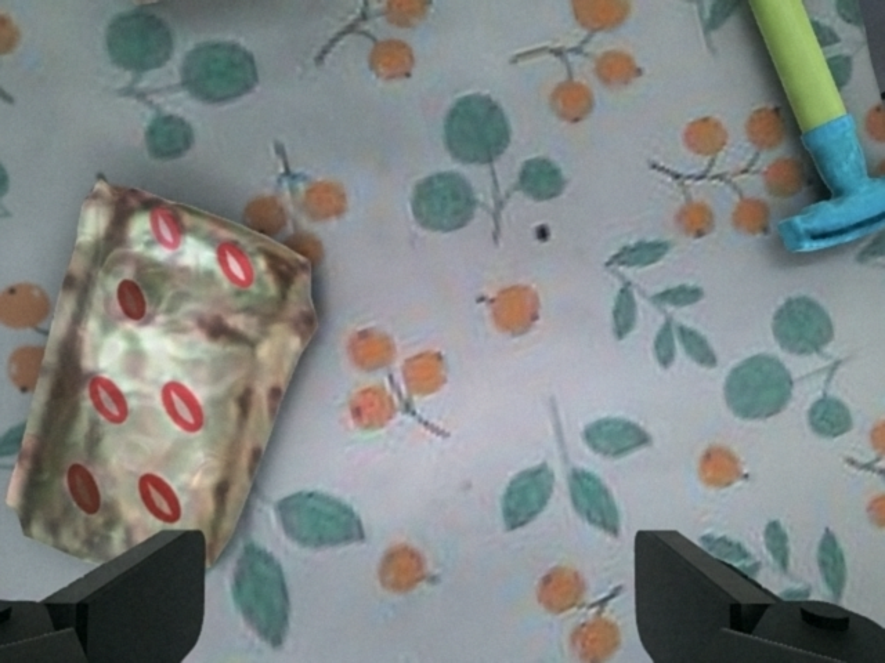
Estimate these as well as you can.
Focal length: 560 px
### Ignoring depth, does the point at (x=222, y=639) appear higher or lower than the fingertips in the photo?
Lower

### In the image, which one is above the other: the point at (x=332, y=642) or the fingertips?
The fingertips

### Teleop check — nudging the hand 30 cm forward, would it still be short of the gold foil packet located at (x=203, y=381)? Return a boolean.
False

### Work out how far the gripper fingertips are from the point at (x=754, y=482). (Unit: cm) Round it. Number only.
23

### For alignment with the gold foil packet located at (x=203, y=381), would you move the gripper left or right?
left

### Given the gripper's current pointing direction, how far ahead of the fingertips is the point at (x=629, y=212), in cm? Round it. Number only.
16

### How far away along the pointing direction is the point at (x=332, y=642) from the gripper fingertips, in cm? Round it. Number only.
16

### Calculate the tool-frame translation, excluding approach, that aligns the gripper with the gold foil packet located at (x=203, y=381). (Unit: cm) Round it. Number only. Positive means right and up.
-10, 4

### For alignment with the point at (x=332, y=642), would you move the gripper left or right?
left

